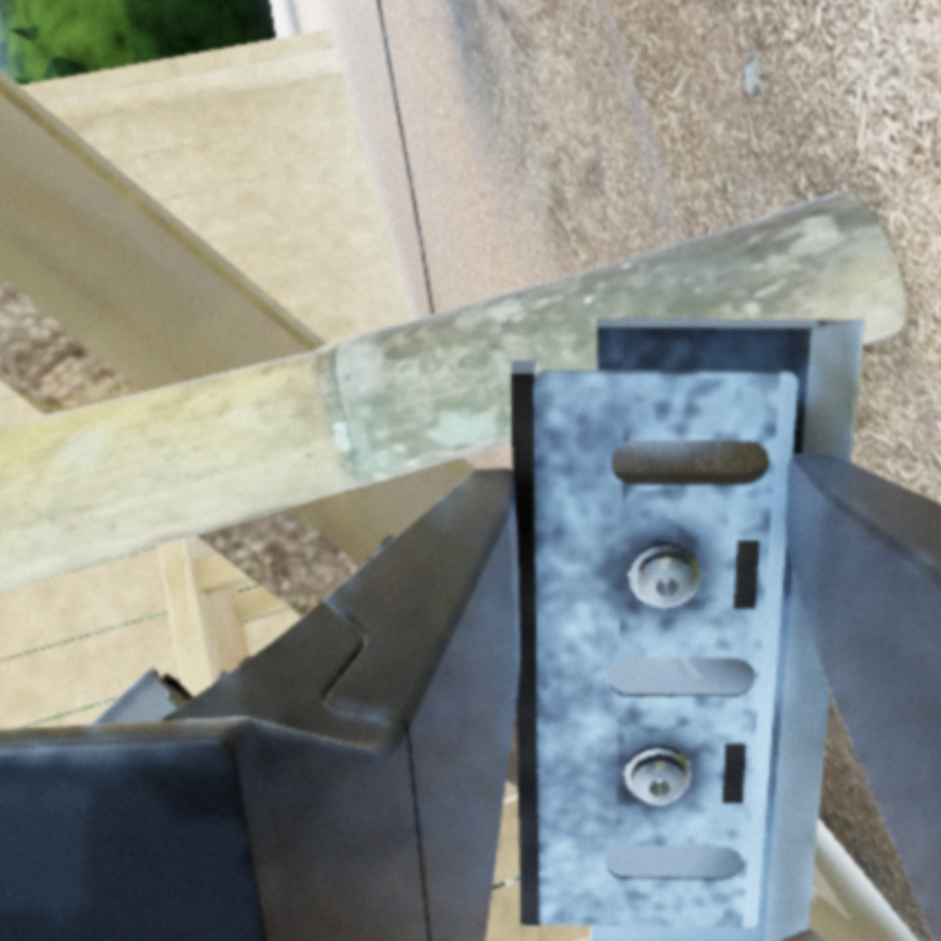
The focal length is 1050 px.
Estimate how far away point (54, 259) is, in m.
0.716
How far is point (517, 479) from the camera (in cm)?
11.0
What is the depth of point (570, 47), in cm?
100.2
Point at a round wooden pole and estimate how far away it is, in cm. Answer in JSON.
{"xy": [292, 441], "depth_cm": 48.8}
